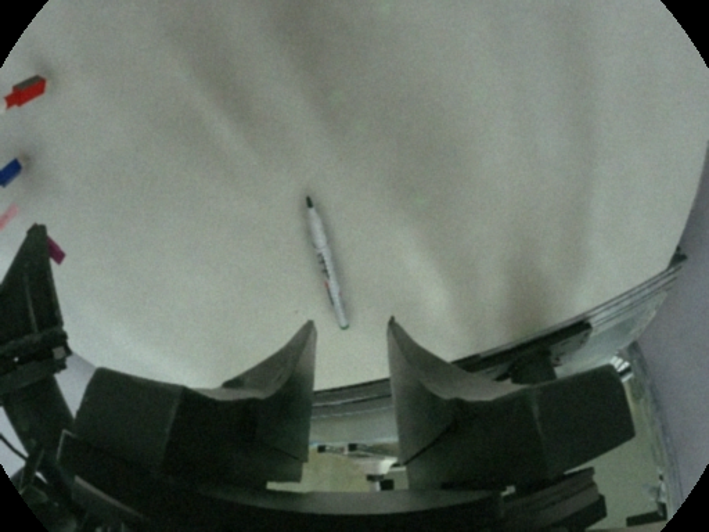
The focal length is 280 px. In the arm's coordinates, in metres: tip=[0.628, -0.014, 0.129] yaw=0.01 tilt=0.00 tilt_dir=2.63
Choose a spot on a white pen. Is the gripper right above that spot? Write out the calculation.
White pen: at (339, 305)
Going straight down, the gripper lands at: (350, 233)
Gap right in the picture ≈ -0.010 m
Gap up in the picture ≈ -0.065 m
Picture right, in the arm's axes = (cos(yaw), sin(yaw)) = (cos(0.01), sin(0.01)) = (1.000, 0.010)
Picture up, in the arm's axes = (-sin(yaw), cos(yaw)) = (-0.010, 1.000)
Move = gap right × picture right + gap up × picture up = -0.010 × (1.000, 0.010) + (-0.065) × (-0.010, 1.000) = (-0.009, -0.065) m
Goal = tip + move = (0.628, -0.014) + (-0.009, -0.065) = (0.619, -0.079) m
Distance to move = √((-0.009)² + (-0.065)²) = 0.066 m
Lined up (within 0.02 m)? 0.066 ≥ 0.02, so no
